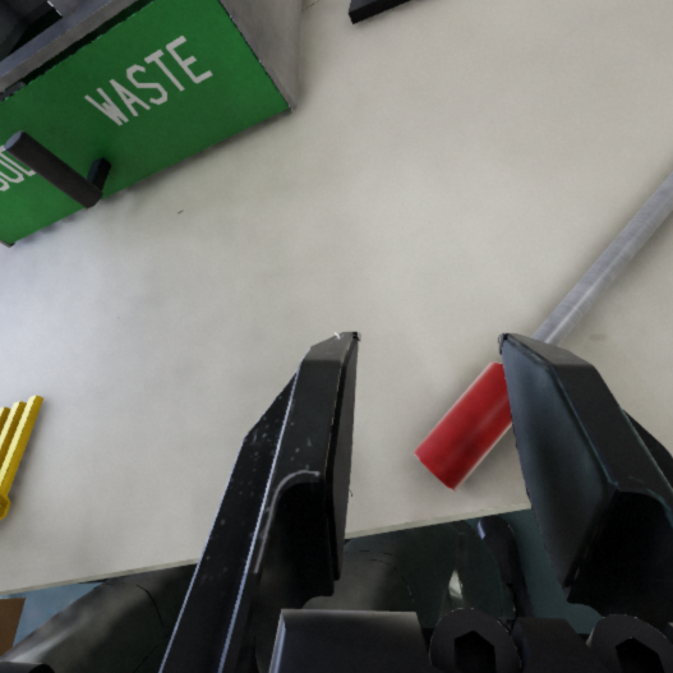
<question>What's the camera depth reading for point (272, 363)?</question>
<answer>199 mm</answer>
<question>Quick one: point (498, 61) nearer the lens than point (665, 382)? Write 1 for yes and 0 for no.</question>
<answer>0</answer>
<question>Identify whichever of point (612, 396) and point (132, 155) lies farther from the camera.</question>
<answer>Point (132, 155)</answer>
<question>Compute the depth of point (192, 5) in camera coordinates.</question>
<answer>232 mm</answer>
